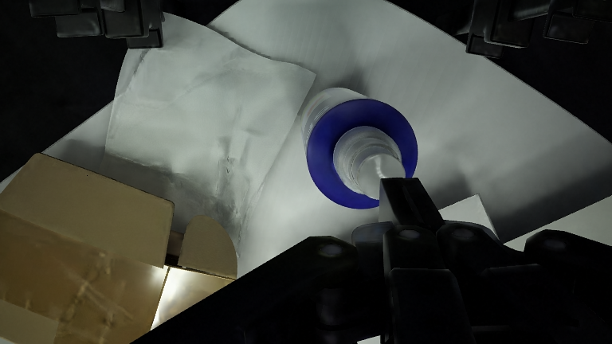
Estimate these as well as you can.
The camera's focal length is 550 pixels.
Seen from the camera, pixel (x=471, y=81) lies at a depth of 0.38 meters.
Seen from the camera, pixel (x=365, y=91) lies at a depth of 0.38 meters.
Seen from the camera, pixel (x=493, y=221) lies at a depth of 0.40 meters.
